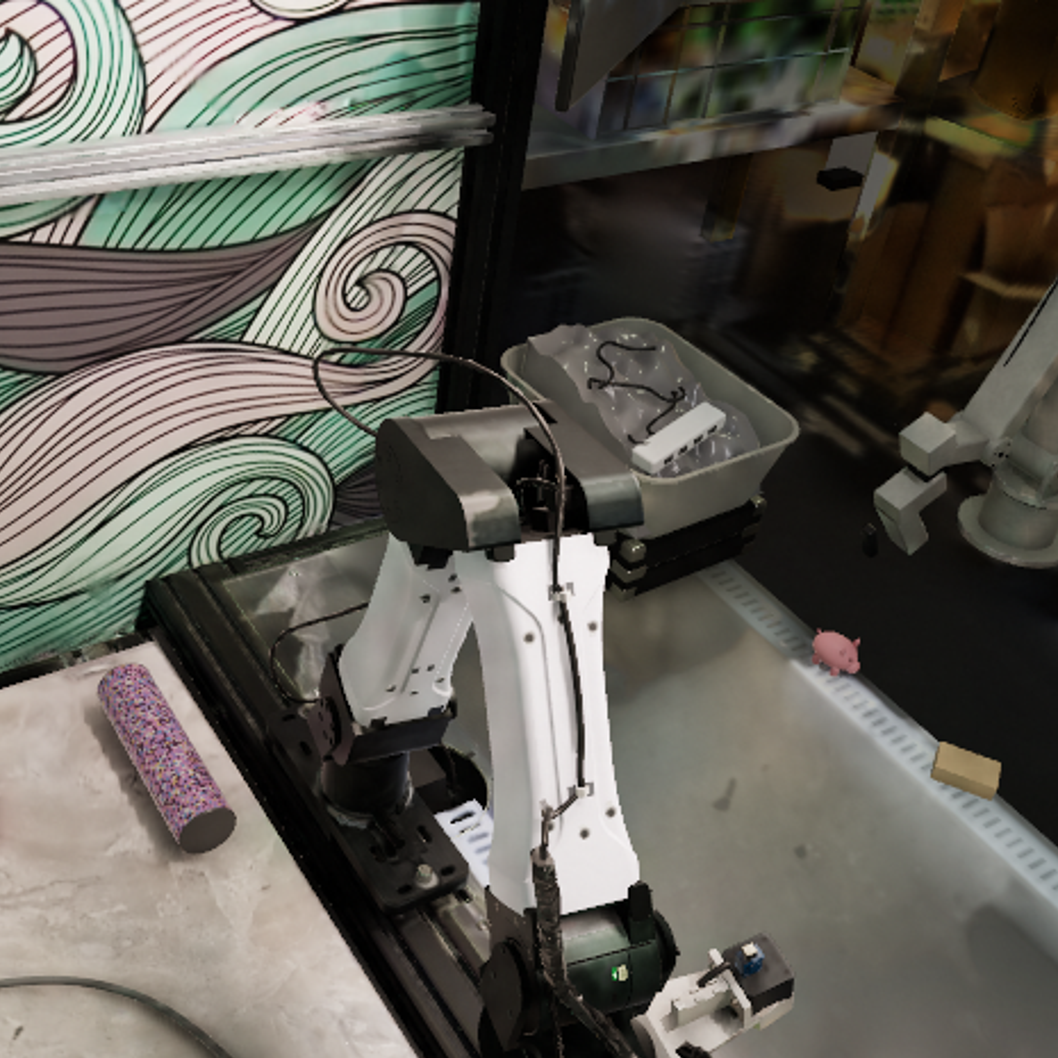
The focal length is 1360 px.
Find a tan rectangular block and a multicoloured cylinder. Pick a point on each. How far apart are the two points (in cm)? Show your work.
Tan rectangular block: at (981, 777), depth ≈ 107.9 cm
Multicoloured cylinder: at (124, 704), depth ≈ 102.9 cm
Difference across the image ≈ 67.4 cm
Depth difference = 107.9 − 102.9 = 5.0 cm
Total distance = √(difference across the image² + depth difference²) = √(67.4² + 5.0²) = 67.6 cm
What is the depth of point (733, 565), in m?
1.291
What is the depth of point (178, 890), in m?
0.950
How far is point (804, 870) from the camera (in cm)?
100.9
